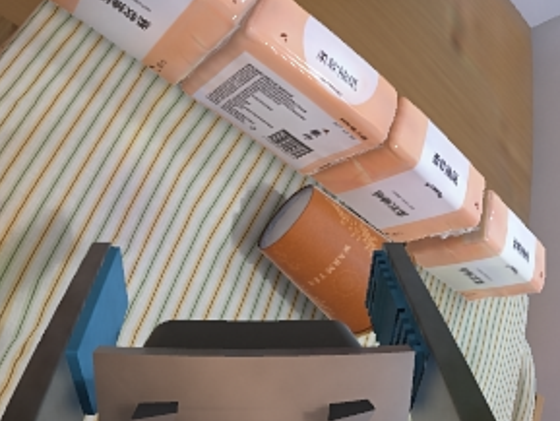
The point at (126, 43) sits 293 millimetres from the camera.
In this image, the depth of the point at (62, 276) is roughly 254 millimetres.
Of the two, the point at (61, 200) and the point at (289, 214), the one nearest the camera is the point at (61, 200).
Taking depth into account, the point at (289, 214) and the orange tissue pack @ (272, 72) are 97 millimetres apart.
